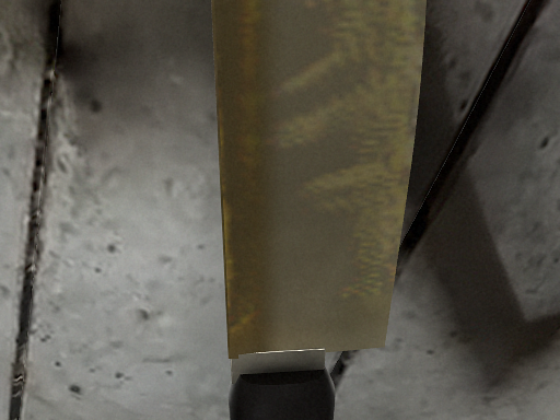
The spot at (445, 155) lies at roughly 0.116 m from the camera.
Looking through the camera, the spot at (372, 118) is about 0.058 m away.
The 3D distance between the spot at (441, 57) and the spot at (372, 118) comes to 0.056 m.
distance from the spot at (170, 368) to the spot at (95, 78) is roughly 0.084 m
The distance from the camera to the spot at (441, 57) is 0.106 m.
